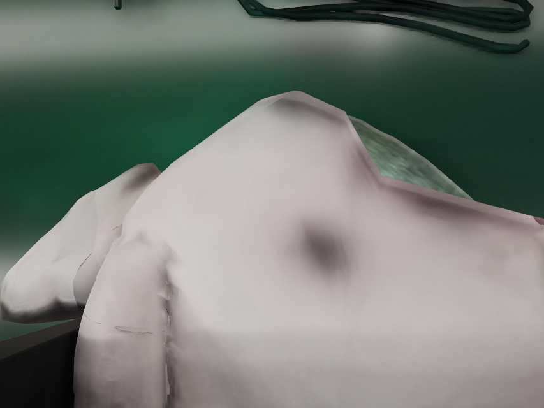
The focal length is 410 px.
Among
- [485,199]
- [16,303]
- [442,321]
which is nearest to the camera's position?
[442,321]

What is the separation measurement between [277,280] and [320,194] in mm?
15

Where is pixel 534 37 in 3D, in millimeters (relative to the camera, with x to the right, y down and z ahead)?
(124, -79, 201)

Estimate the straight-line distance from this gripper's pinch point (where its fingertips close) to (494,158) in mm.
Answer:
155

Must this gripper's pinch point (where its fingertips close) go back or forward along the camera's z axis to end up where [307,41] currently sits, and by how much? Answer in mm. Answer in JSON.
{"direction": "forward", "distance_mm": 124}

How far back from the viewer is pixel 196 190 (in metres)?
0.06

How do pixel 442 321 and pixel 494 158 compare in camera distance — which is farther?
pixel 494 158

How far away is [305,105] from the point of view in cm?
7.5

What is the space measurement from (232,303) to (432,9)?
0.20m

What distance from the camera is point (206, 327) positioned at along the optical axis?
0.179 feet

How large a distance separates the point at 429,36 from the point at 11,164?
0.21 metres

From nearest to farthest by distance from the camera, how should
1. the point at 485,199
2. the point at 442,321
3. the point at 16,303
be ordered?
the point at 442,321, the point at 16,303, the point at 485,199

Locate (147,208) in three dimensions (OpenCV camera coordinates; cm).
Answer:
(-2.0, 0.1, 6.5)

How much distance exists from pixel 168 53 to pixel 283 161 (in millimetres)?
155

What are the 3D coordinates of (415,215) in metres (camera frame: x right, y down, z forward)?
(0.021, 0.002, 0.061)

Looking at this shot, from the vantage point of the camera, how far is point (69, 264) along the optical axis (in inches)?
2.68

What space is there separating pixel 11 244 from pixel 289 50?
0.515ft

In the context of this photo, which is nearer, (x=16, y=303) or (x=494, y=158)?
(x=16, y=303)

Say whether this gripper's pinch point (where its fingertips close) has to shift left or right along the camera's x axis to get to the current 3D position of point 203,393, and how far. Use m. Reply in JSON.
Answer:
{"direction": "left", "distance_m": 0.017}

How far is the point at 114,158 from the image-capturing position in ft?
0.62

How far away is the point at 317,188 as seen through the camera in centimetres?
6.4

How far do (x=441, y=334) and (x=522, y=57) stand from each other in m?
0.20

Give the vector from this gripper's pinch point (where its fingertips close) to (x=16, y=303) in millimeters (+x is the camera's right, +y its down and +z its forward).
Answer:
(-59, -5, 5)

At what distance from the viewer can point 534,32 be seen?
201 mm

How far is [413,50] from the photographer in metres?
0.20

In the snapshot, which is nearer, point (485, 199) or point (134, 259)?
point (134, 259)

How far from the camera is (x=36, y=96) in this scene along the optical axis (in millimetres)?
193
